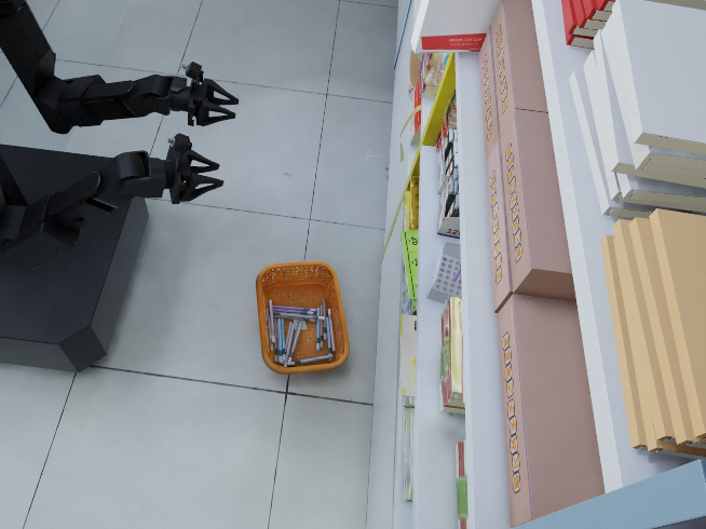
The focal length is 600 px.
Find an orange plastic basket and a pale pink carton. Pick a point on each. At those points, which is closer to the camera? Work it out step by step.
Orange plastic basket: at (268, 357), depth ≈ 168.4 cm
Pale pink carton: at (488, 72), depth ≈ 109.3 cm
Depths: 109.3 < 168.4
Closer to the camera: pale pink carton
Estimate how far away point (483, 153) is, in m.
1.045
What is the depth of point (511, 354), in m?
0.793
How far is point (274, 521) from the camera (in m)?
1.534
